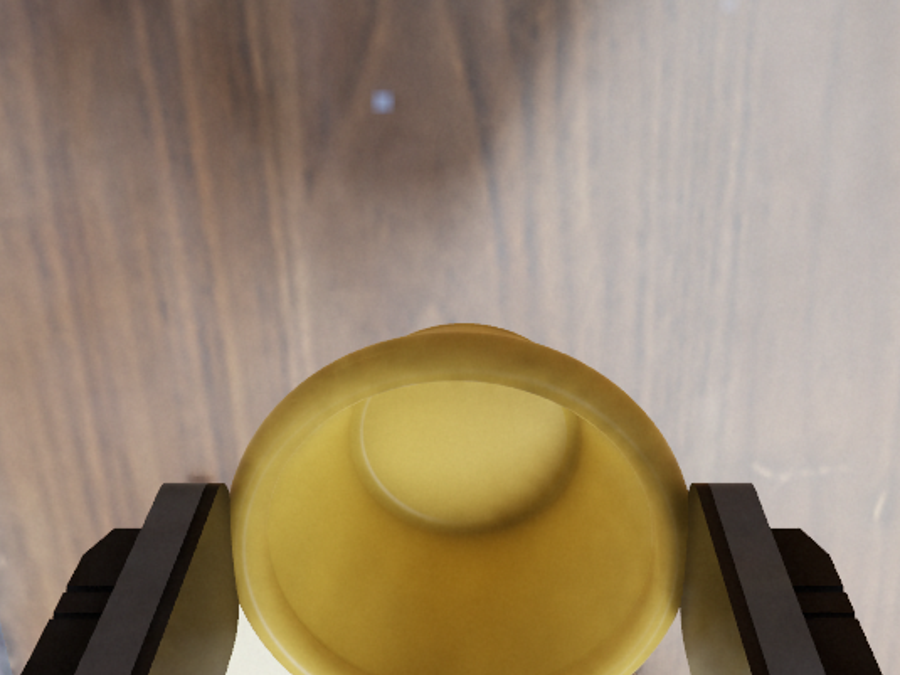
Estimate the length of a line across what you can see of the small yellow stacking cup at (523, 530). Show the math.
Actual size: about 5.3 cm
Opposite edges: (230, 530), (687, 530)
Size in the image = 687 - 230 = 457 px
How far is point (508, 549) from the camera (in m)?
0.169
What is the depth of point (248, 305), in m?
0.221
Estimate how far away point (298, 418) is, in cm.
13.3
